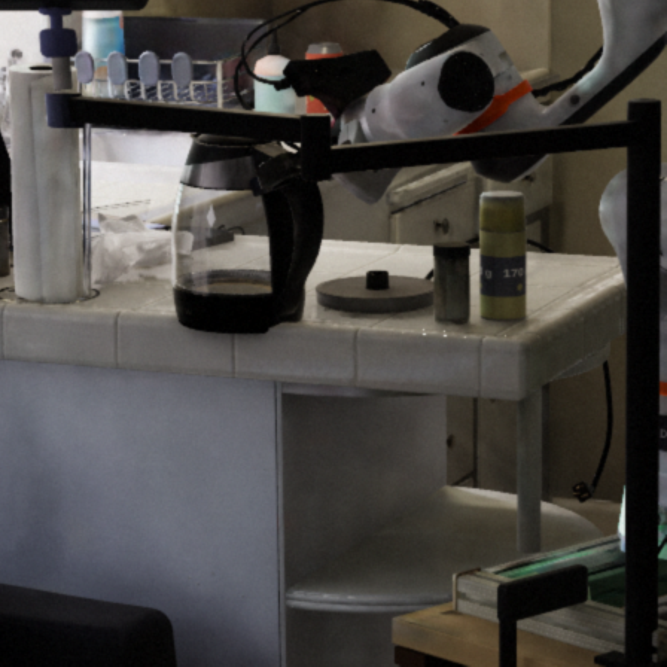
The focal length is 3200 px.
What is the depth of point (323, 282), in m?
3.929
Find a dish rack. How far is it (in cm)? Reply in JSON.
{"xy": [119, 70], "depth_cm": 538.9}
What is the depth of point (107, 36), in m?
5.465
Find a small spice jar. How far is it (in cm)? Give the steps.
Location: (447, 285)
Opposite edges: (451, 259), (451, 326)
Size in the image = 326 − 259 = 67 px
Physical size ≈ 7.9 cm
Distance = focal length × physical size ÷ size in the image = 3200 × 7.9 ÷ 67 = 377.3 cm
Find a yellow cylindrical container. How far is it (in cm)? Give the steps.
Location: (503, 271)
Opposite edges: (503, 232), (503, 321)
Size in the image = 321 − 232 = 89 px
Physical size ≈ 10.6 cm
Distance = focal length × physical size ÷ size in the image = 3200 × 10.6 ÷ 89 = 381.1 cm
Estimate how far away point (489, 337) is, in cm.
365.1
